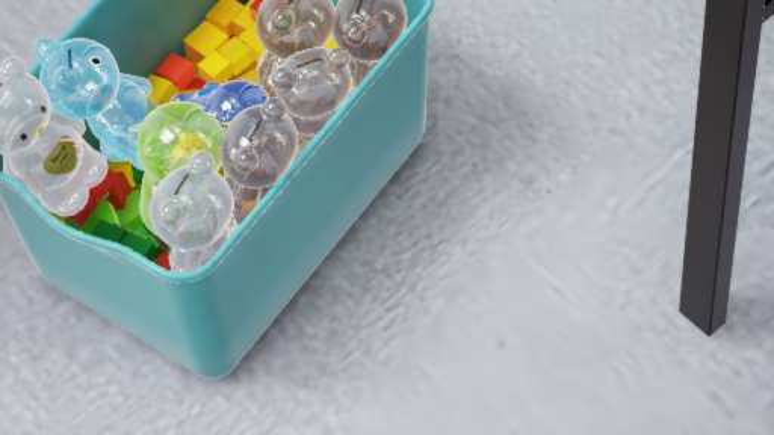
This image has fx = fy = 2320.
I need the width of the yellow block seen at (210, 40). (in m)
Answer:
0.04 m
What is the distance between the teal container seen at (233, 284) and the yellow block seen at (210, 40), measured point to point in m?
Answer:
0.35 m
